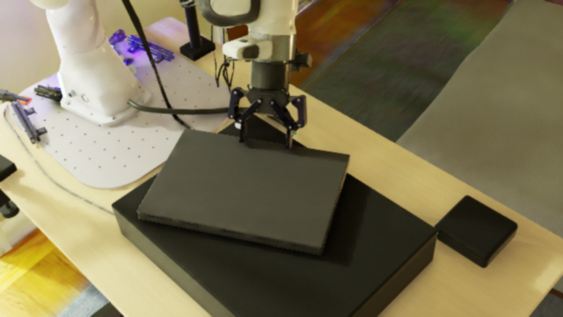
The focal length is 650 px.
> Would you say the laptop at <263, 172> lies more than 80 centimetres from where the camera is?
yep
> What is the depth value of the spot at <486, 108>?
~212 centimetres
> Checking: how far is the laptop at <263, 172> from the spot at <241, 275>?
~22 centimetres
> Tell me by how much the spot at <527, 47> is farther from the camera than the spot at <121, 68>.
~85 centimetres
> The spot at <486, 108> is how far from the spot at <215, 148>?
~119 centimetres
